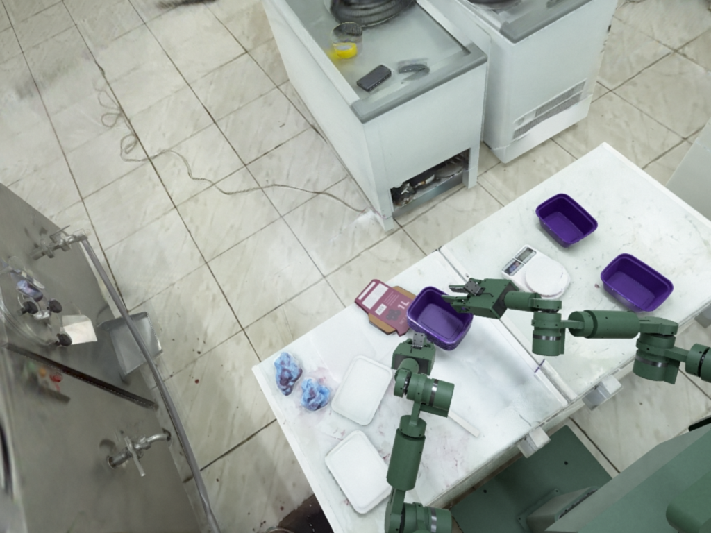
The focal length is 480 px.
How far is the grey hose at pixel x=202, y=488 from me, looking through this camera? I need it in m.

1.76 meters

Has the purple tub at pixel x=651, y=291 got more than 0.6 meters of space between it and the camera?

Yes

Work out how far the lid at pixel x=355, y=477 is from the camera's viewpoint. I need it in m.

1.27 meters

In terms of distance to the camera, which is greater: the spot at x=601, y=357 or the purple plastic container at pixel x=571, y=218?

The purple plastic container at pixel x=571, y=218

